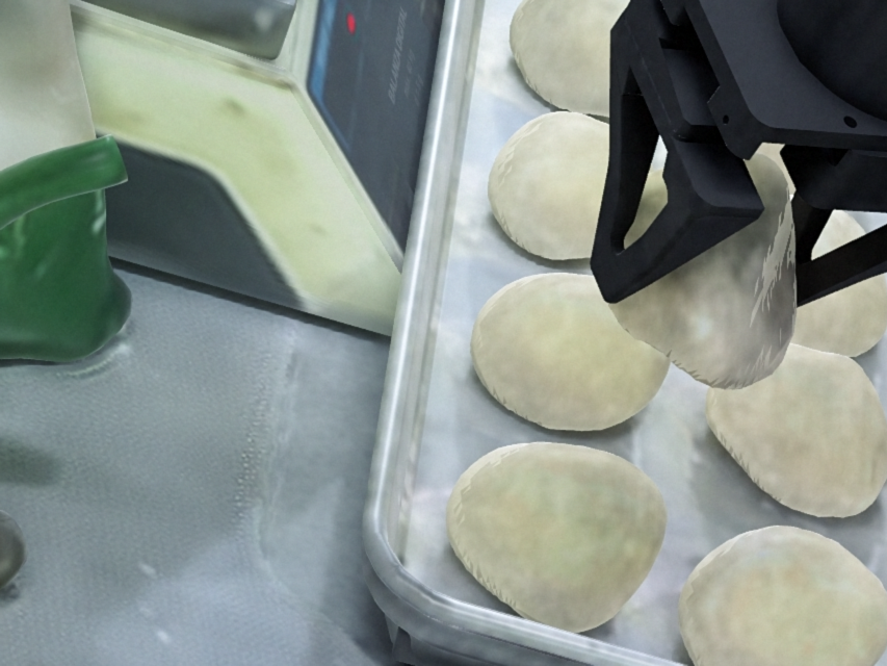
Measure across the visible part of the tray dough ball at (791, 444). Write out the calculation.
True size ≈ 5.2 cm
Endpoints: (744, 470), (879, 398)
Size in pixels = √((879 - 744)² + (470 - 398)²) = 153 px
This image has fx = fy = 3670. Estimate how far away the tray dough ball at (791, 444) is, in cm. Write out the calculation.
Depth = focal length · true size / size in pixels = 3670 · 5.2 / 153 = 124.7 cm
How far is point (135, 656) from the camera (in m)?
1.134
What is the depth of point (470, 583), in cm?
117.3
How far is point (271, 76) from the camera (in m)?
1.213
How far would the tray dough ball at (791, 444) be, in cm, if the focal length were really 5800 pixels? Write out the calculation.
Depth = focal length · true size / size in pixels = 5800 · 5.2 / 153 = 197.1 cm
